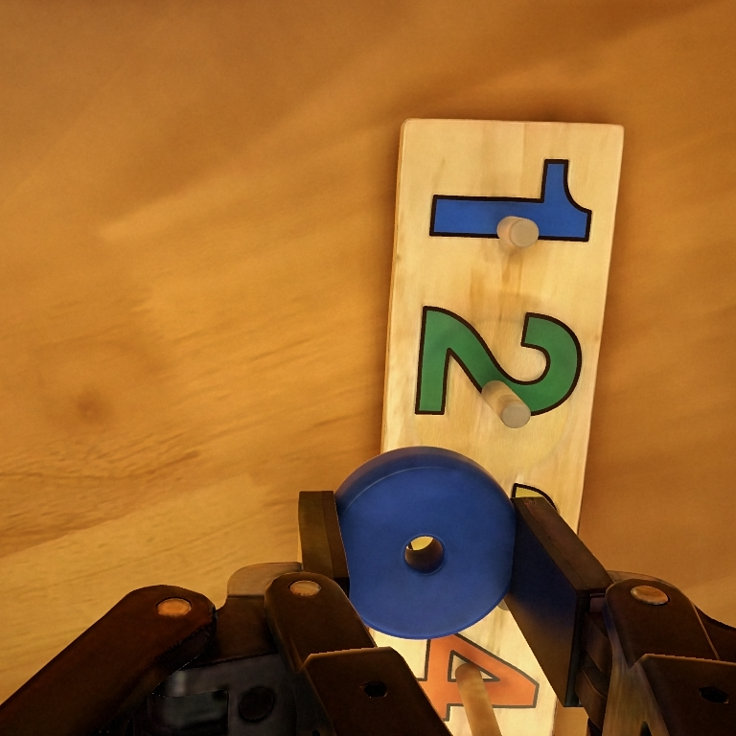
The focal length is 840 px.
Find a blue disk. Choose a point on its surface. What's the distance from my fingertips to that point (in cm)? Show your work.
Where the fingertips would meet: at (417, 540), depth ≈ 16.7 cm
Blue disk: at (467, 575), depth ≈ 16.1 cm
Forward = object depth − fingertip depth = 16.1 − 16.7 = -0.6 cm
Right of the fingertips ≈ 0.8 cm
Down from the fingertips ≈ 0.5 cm
Straight-line distance = √(forward² + right² + down²) = √((-0.6)² + 0.8² + 0.5²) = 1.1 cm
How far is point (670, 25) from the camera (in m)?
0.207
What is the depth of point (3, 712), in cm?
9.1
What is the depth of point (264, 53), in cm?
20.8
